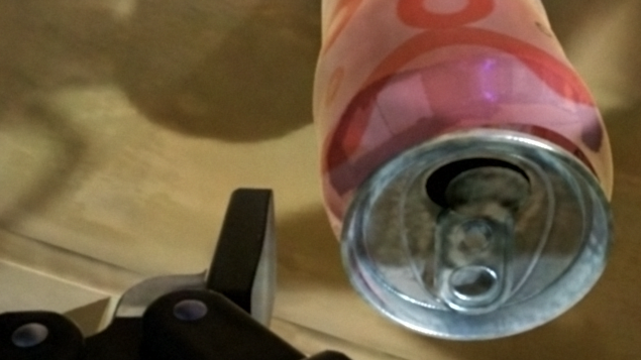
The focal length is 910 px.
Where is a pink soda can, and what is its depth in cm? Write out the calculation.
Pixel: (491, 180)
Endpoints: (315, 128), (594, 101)
Apparent span = sqrt((594 - 315)^2 + (128 - 101)^2) = 280 px
Real span: about 5.8 cm
Distance from the camera = focal length * real span / apparent span = 910 * 5.8 / 280 = 18.9 cm
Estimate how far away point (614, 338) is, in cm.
36.6
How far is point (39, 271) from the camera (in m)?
0.331
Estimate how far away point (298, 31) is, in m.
0.291
